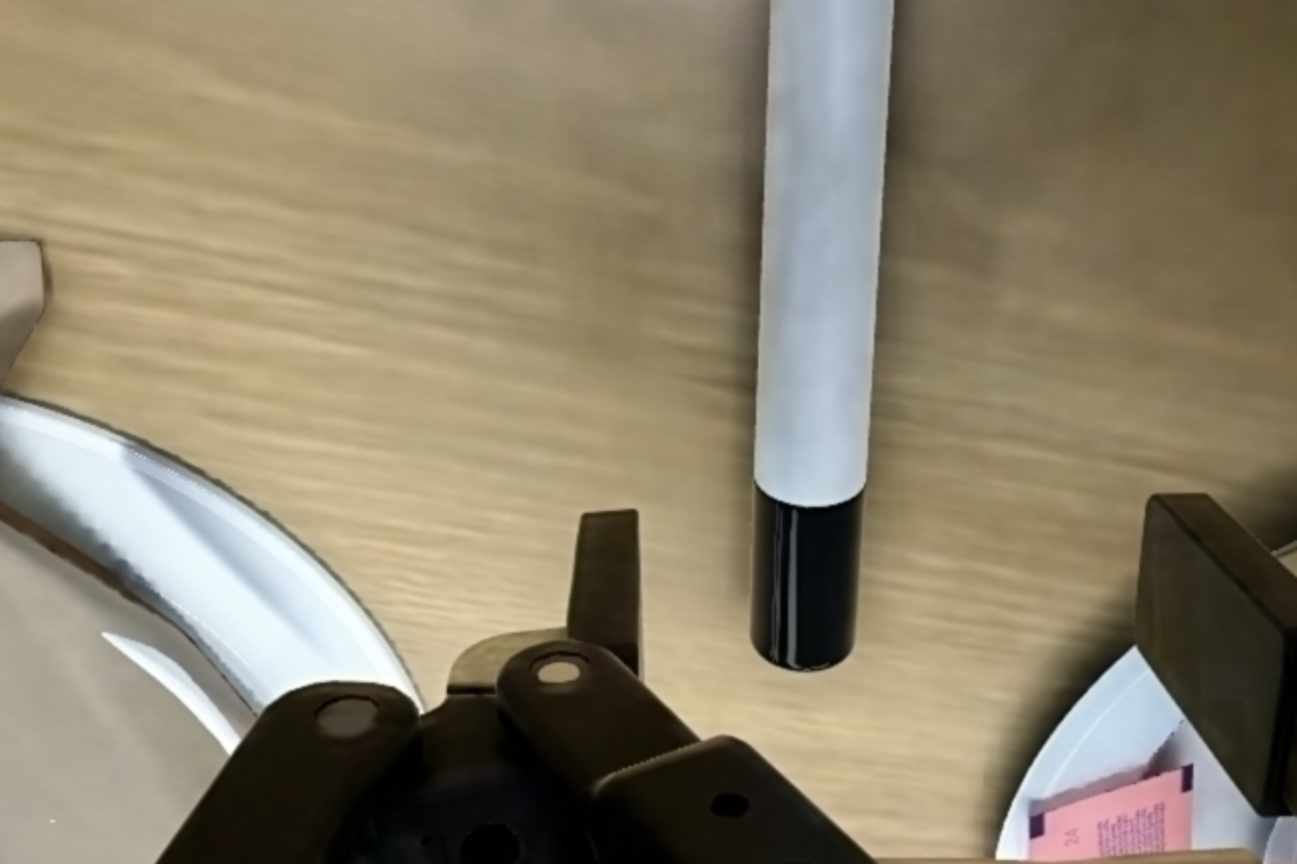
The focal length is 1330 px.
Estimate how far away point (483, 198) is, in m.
0.20
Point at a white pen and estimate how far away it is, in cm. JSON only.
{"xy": [819, 32], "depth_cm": 17.3}
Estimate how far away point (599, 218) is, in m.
0.20
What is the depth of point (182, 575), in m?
0.23
